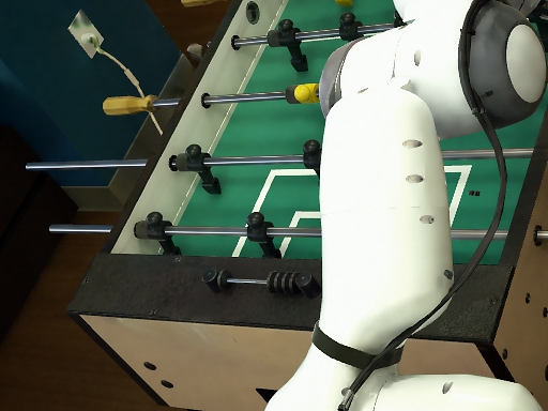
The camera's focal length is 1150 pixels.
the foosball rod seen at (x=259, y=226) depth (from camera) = 1.8m
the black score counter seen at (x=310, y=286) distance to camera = 1.6m
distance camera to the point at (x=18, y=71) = 3.0m
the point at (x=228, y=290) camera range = 1.7m
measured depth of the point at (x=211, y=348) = 1.8m
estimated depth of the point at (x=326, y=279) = 1.0m
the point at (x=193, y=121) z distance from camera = 2.1m
